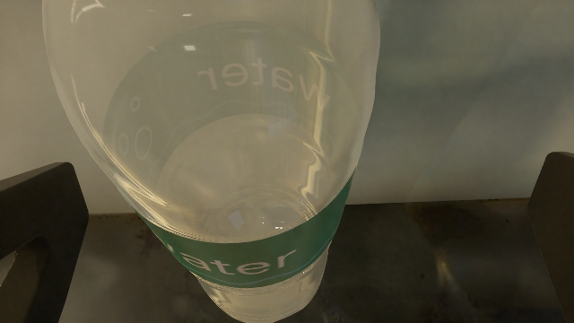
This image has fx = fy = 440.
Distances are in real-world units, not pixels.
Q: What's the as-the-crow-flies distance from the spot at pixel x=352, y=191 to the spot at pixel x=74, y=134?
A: Around 12.7 centimetres, point to point.
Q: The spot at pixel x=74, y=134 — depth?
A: 16.1 centimetres.
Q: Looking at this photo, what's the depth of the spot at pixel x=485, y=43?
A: Around 12.7 centimetres.
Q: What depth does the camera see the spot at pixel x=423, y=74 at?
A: The depth is 13.9 centimetres.
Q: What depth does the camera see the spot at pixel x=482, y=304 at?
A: That's 21.1 centimetres.
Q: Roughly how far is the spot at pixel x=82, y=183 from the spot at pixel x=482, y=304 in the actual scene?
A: About 19.5 centimetres, straight-line.
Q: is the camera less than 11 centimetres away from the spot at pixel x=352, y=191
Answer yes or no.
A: No.
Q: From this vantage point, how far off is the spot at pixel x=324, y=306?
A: 21.0 centimetres.
